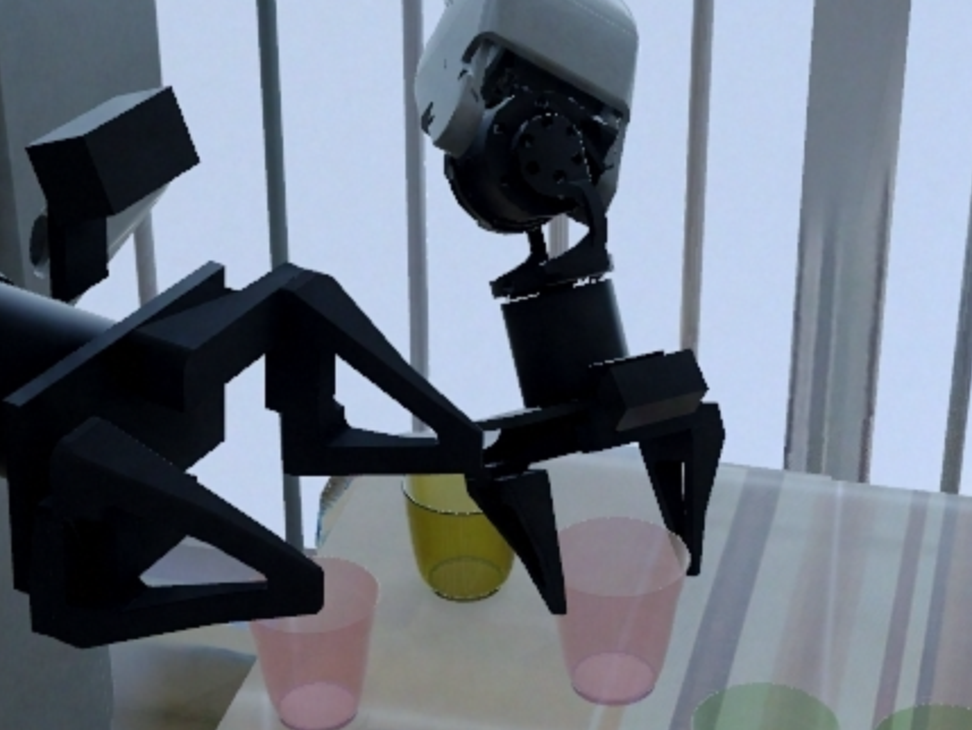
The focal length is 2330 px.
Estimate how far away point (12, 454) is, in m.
0.660
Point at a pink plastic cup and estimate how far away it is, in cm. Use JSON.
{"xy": [615, 604], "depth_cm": 113.0}
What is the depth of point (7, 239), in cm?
102.0
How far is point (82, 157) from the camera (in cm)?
64.1
